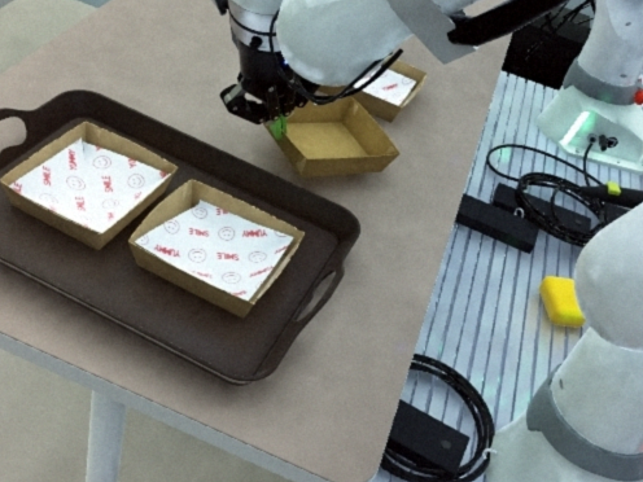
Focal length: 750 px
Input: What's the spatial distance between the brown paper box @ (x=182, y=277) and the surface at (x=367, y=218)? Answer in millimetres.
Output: Around 272 millimetres, point to point.
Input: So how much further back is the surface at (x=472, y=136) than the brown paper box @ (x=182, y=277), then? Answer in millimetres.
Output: The surface at (x=472, y=136) is 383 millimetres farther back.
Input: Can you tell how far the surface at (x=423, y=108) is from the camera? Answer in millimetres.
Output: Estimated at 1140 millimetres.
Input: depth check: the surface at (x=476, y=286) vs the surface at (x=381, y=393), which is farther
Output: The surface at (x=476, y=286) is deeper.
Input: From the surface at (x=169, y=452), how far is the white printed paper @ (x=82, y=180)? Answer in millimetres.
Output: They're about 953 millimetres apart.
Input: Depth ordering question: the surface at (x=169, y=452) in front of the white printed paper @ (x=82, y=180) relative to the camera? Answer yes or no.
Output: no
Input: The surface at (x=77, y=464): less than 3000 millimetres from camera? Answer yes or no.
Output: yes
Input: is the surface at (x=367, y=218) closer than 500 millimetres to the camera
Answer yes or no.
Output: no
